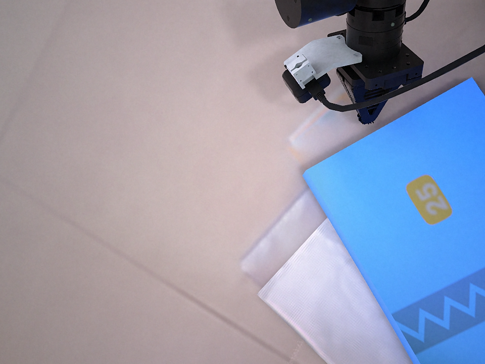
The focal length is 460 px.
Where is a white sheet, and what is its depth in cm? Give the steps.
Position in the image: (350, 324)
Endpoints: (297, 334), (370, 290)
Apparent size = √((370 - 297)² + (334 - 290)²) = 85 px
Actual size ≈ 10.8 cm
Depth = focal length · actual size / apparent size = 460 · 10.8 / 85 = 58.4 cm
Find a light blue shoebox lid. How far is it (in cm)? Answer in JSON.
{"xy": [456, 190], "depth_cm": 53.4}
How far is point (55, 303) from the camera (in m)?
0.655
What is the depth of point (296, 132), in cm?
60.4
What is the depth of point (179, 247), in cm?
62.5
